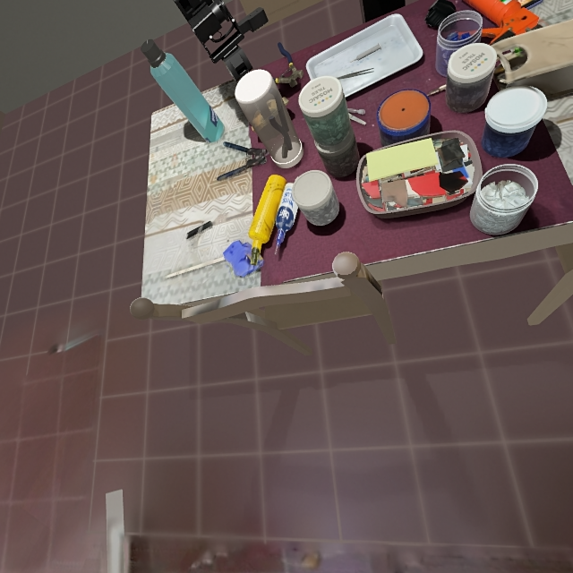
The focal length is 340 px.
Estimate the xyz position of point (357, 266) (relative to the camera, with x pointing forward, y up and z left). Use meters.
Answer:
(0.512, 0.030, -0.107)

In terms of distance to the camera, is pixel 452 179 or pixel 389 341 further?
pixel 389 341

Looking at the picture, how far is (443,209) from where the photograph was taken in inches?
32.44

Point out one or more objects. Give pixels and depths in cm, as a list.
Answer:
- blue container (399, 108): 83.8 cm
- white tray (396, 49): 100.3 cm
- wooden chair (353, 301): 113.5 cm
- teal bottle (164, 65): 91.0 cm
- crumpled blue scrap (242, 252): 97.0 cm

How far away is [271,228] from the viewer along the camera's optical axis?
0.946m

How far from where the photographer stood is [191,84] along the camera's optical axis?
98.5 centimetres

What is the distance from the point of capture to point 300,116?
1064 mm

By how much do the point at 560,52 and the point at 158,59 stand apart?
0.952m

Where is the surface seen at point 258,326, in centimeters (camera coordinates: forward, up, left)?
(108.8, -12.8, 9.0)

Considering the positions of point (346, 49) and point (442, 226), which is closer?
point (442, 226)

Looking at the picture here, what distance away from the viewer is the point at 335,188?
0.947 metres

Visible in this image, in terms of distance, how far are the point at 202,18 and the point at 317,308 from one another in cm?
85.6

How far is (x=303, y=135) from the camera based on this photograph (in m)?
1.038

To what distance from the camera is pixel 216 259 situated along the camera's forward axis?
1009 millimetres

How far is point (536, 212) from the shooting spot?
2.462 ft

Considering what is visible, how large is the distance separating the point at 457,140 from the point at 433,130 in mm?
112

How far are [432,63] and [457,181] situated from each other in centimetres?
43.1

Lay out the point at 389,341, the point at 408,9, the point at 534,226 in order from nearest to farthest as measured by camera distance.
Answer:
the point at 534,226
the point at 408,9
the point at 389,341
